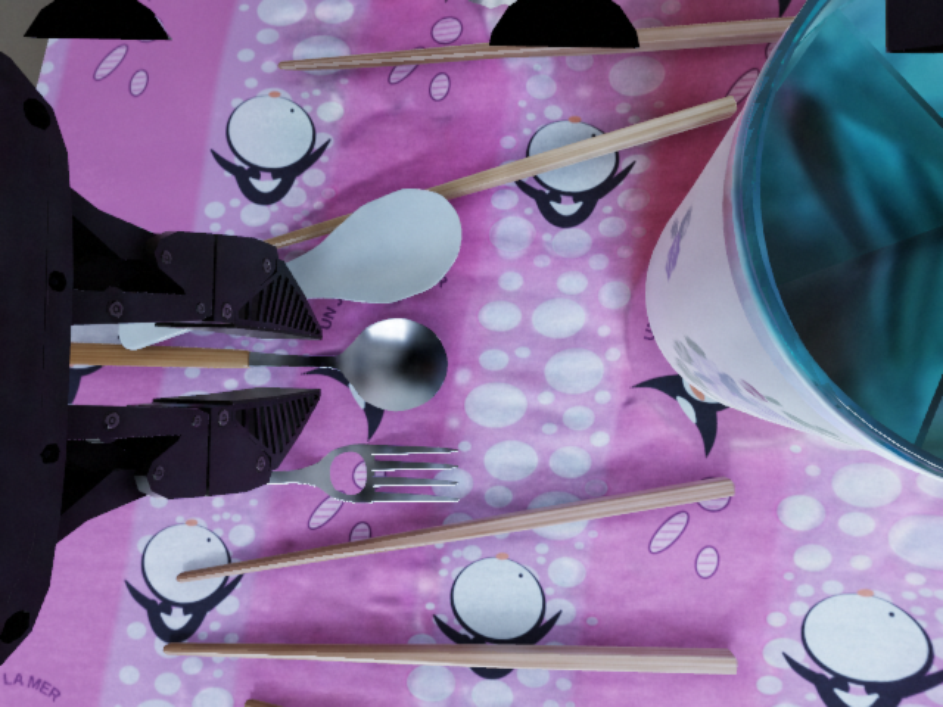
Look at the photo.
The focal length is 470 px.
> Sideways and up-down adjustment to point the claw at pixel (678, 27)?
right by 167 millimeters and up by 146 millimeters
> Does the fork lie closer than 28 millimeters to the tips of the claw? Return a boolean.
false
> How far does the TCP still need to travel forward to reach the level of pixel (482, 173)?
~9 millimeters
> Distance from the jaw tips to the white spoon at (369, 270) along the approach axis?
~13 millimeters
> Would the gripper have to move left or right to meet the white spoon at (369, 270)?
right
> Move the jaws to point at the steel spoon at (382, 361): how far each way?
right by 37 millimeters and up by 1 millimeter
> In the direction the fingers point, how far is pixel (374, 280) ahead of the jaws?
~11 millimeters
